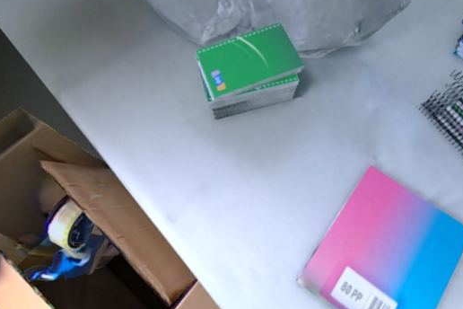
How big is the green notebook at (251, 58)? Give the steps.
Real span ~ 13.0 cm
Opposite edges: (205, 75), (292, 44)
Span in the image = sqrt((292 - 205)**2 + (75 - 44)**2) = 92 px
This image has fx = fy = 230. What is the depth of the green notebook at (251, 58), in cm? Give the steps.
Depth = focal length * real span / span in the image = 230 * 13.0 / 92 = 32.5 cm
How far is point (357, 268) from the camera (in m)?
0.304
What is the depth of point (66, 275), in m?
0.372
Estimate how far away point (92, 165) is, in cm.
45.3
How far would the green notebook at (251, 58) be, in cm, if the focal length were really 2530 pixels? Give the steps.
Depth = focal length * real span / span in the image = 2530 * 13.0 / 92 = 357.5 cm
